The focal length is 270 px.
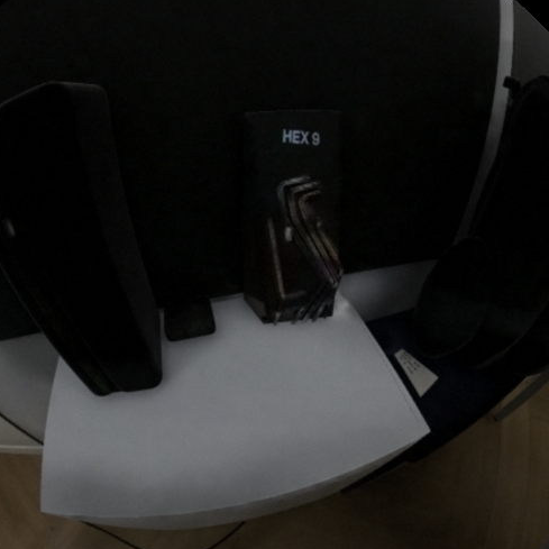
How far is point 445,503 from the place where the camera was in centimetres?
48.3

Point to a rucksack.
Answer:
(541, 300)

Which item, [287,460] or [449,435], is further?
[449,435]

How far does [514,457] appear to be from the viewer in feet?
1.776

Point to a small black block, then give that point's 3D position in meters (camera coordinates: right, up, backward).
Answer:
[193,310], at (-0.101, -0.044, -0.325)

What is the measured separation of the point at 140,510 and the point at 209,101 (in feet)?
1.264

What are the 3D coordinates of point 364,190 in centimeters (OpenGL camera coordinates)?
(11.9, 11.3, -33.8)

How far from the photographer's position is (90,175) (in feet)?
0.454

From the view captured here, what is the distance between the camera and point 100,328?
185 millimetres

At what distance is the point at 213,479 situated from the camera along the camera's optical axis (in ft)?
0.615

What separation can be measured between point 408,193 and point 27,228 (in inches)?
17.26

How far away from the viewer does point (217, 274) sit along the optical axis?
34.7cm

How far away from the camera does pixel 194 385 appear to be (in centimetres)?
26.7

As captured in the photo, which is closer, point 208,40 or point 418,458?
point 208,40

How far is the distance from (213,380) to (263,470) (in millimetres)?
113

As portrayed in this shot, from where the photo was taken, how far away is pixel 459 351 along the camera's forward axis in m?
0.330

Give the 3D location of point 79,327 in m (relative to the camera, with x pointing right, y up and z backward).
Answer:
(-0.158, -0.039, -0.177)

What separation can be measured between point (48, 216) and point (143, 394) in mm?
213

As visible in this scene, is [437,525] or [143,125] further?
[437,525]
